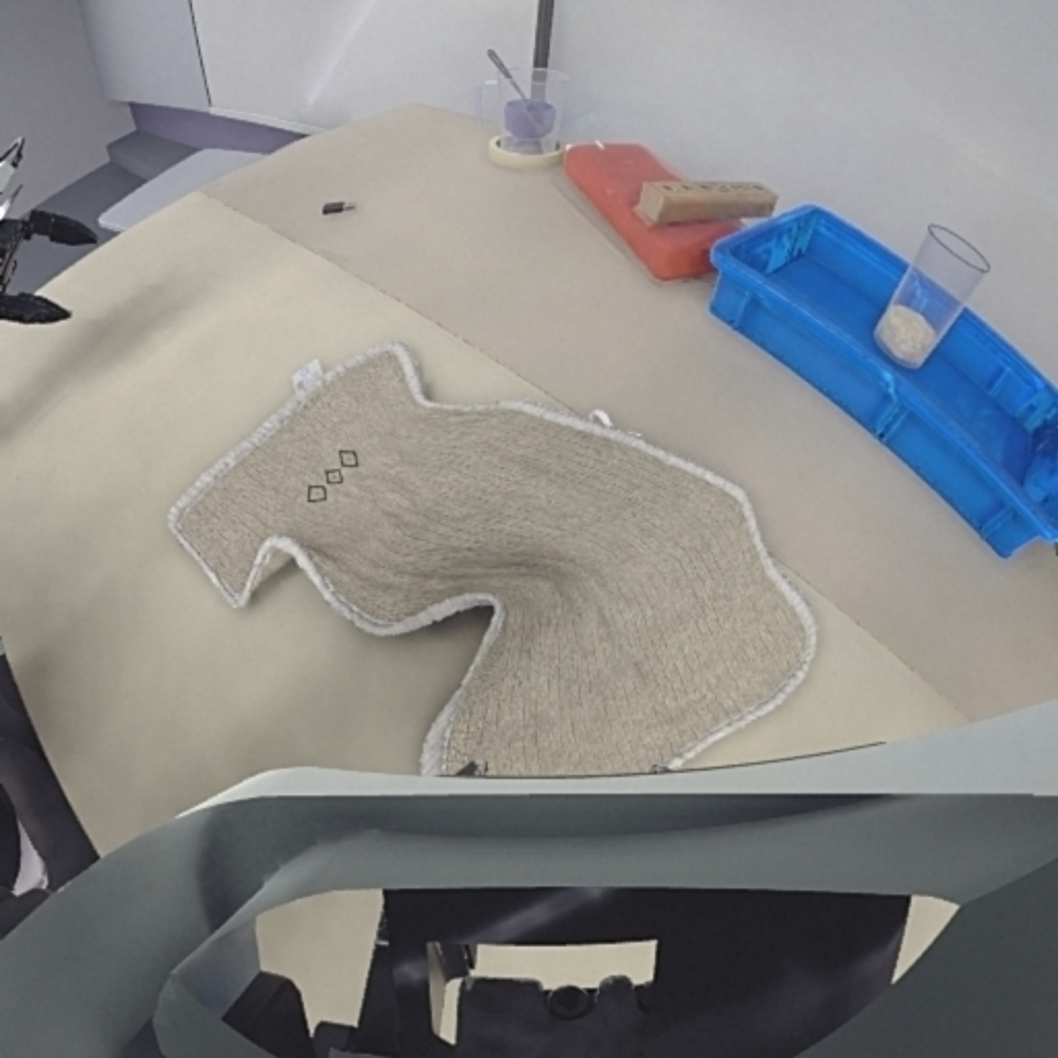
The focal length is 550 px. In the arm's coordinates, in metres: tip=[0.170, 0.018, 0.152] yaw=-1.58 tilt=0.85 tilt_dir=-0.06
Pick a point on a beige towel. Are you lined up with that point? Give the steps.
Beige towel: pixel (536, 501)
Where the gripper would land, going straight down: (535, 793)
Error right in the image ≈ 0.001 m
Error up in the image ≈ 0.153 m
Image right, in the arm's axes = (cos(yaw), sin(yaw)) = (cos(-1.58), sin(-1.58)) = (-0.009, -1.000)
Image up, in the arm's axes = (-sin(yaw), cos(yaw)) = (1.000, -0.009)
Move = error right · image right + error up · image up = 0.001 · (-0.009, -1.000) + 0.153 · (1.000, -0.009) = (0.153, -0.002) m
New position = tip + move = (0.170, 0.018) + (0.153, -0.002) = (0.323, 0.016) m
Length of the move = √(0.153² + (-0.002)²) = 0.153 m
Lined up (within 0.02 m)? 0.153 ≥ 0.02, so no
